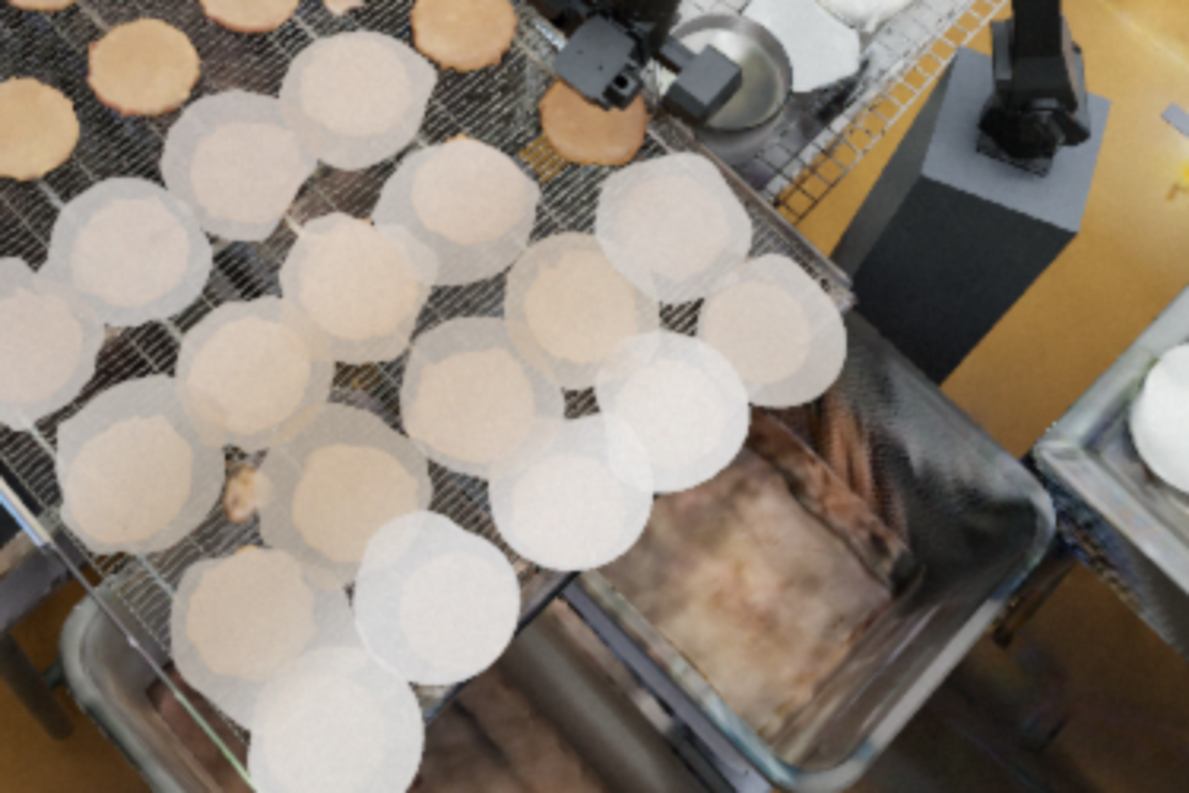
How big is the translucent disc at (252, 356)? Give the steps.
Actual size ≈ 11.9 cm
Edges: (218, 308), (302, 428)
Apparent size = √((302 − 218)² + (428 − 308)²) = 146 px
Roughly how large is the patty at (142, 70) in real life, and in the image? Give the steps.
Actual size ≈ 9.0 cm
Edges: (98, 100), (186, 41)
Apparent size = √((186 − 98)² + (100 − 41)²) = 106 px
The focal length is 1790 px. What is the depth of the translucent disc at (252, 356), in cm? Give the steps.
Distance = focal length × actual size / apparent size = 1790 × 11.9 / 146 = 145.9 cm
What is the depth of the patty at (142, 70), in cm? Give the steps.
Distance = focal length × actual size / apparent size = 1790 × 9.0 / 106 = 152.0 cm
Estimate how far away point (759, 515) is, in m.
1.702
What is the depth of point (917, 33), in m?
1.932
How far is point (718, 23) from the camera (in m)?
1.839
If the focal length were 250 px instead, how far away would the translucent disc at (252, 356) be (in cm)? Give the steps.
Distance = focal length × actual size / apparent size = 250 × 11.9 / 146 = 20.4 cm
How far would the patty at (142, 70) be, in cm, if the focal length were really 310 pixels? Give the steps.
Distance = focal length × actual size / apparent size = 310 × 9.0 / 106 = 26.3 cm
